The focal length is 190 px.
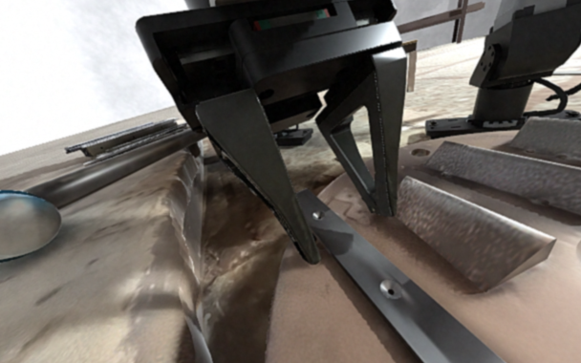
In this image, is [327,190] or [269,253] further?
[269,253]

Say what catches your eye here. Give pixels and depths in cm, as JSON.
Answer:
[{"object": "perforated metal strip", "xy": [414, 323], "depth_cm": 7.4}]

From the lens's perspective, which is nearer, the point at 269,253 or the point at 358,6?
the point at 358,6

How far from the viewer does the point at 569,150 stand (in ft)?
0.45

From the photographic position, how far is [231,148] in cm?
6.3

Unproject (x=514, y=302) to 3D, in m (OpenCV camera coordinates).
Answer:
(0.090, 0.049, 0.075)

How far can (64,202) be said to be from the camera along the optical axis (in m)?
0.19

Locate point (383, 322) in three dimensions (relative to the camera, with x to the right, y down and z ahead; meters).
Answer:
(0.039, 0.059, 0.080)

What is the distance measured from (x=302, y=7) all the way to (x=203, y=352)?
0.479ft

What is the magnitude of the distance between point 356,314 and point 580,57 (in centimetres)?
118.7

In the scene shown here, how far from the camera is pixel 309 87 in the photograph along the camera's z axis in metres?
0.08

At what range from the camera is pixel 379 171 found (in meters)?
0.09

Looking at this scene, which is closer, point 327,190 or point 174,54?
point 174,54

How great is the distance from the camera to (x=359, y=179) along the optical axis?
4.40 inches

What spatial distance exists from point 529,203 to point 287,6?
0.17m

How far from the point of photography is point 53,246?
15.7cm

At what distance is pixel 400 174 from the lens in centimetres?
16.6

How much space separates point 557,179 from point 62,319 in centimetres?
27.5
